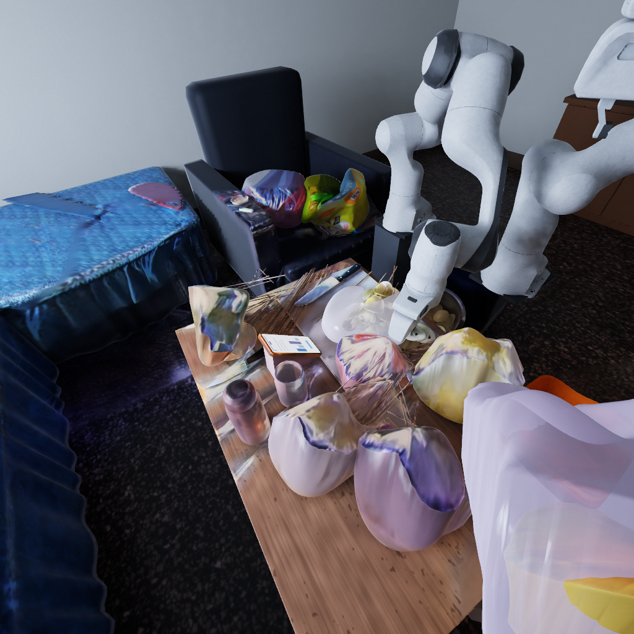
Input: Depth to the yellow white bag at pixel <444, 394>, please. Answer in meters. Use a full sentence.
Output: In camera coordinates, the yellow white bag at pixel <444, 394> has a depth of 0.679 meters.
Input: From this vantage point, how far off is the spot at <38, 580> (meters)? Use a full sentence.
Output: The distance from the camera to the spot at <38, 580> is 0.621 meters.
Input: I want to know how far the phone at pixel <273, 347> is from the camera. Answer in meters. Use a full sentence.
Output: The z-distance from the camera to the phone at pixel <273, 347> is 0.744 meters.
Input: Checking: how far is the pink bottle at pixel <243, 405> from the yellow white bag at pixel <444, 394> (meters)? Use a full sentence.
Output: The distance separating the pink bottle at pixel <243, 405> and the yellow white bag at pixel <444, 394> is roughly 0.424 meters.
